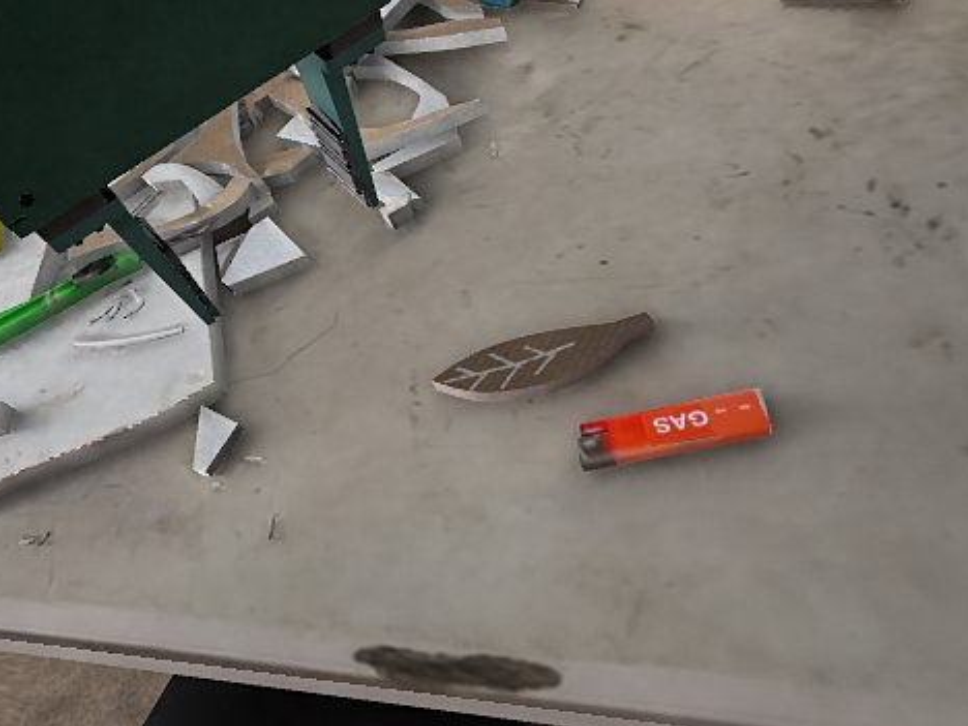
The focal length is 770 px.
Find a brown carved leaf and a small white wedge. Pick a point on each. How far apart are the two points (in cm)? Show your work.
Brown carved leaf: at (540, 356), depth ≈ 38.5 cm
Small white wedge: at (216, 443), depth ≈ 41.5 cm
Offset in the image plane ≈ 18.0 cm
Depth offset = 41.5 − 38.5 = 3.0 cm
Distance = √(offset in the image plane² + depth offset²) = √(18.0² + 3.0²) = 18.2 cm
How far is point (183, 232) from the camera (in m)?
0.483
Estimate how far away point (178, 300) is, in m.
0.464
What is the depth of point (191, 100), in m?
0.247
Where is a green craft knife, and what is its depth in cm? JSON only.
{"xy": [102, 267], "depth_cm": 47.5}
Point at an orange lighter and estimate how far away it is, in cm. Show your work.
Location: (702, 414)
Edge pixels: (577, 448), (767, 411)
Size in pixels = √((767 − 577)² + (448 − 411)²) = 194 px
True size ≈ 8.6 cm
Distance = focal length × true size / size in pixels = 770 × 8.6 / 194 = 34.1 cm
